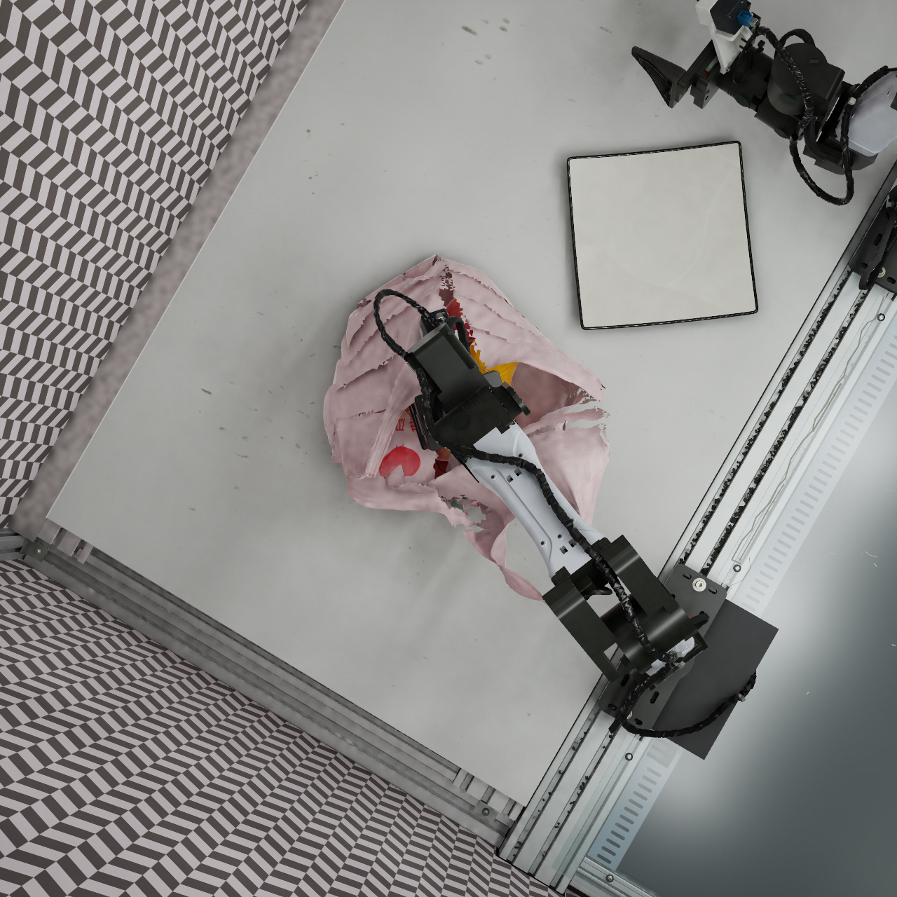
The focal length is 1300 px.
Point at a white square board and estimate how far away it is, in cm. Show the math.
Pixel: (652, 230)
Opposite edges: (572, 245), (749, 227)
Size in the image = √((749 − 572)² + (245 − 227)²) = 178 px
Real size ≈ 21.4 cm
Distance = focal length × real size / size in the image = 1300 × 21.4 / 178 = 156.3 cm
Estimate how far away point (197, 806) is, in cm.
117.7
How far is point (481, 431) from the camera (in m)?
1.256
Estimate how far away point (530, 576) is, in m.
1.589
